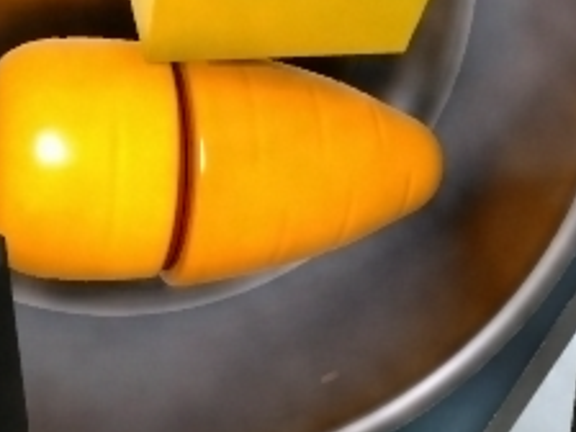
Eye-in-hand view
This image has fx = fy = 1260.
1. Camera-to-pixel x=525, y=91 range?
~198 mm
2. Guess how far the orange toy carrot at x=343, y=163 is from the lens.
~189 mm
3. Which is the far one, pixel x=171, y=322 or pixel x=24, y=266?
pixel x=171, y=322
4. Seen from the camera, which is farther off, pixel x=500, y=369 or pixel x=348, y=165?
pixel x=500, y=369
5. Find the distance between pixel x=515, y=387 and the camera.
~267 mm
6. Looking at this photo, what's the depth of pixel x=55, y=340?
~207 mm
